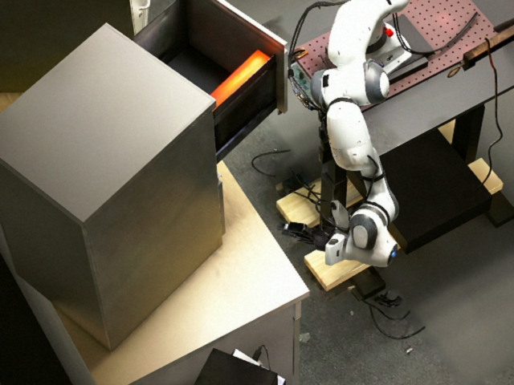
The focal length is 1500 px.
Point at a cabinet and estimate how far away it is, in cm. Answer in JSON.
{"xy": [116, 128], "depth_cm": 365.1}
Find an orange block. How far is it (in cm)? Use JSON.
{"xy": [220, 96], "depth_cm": 382.4}
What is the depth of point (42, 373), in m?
5.028
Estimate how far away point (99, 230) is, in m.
3.597
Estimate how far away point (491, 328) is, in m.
5.088
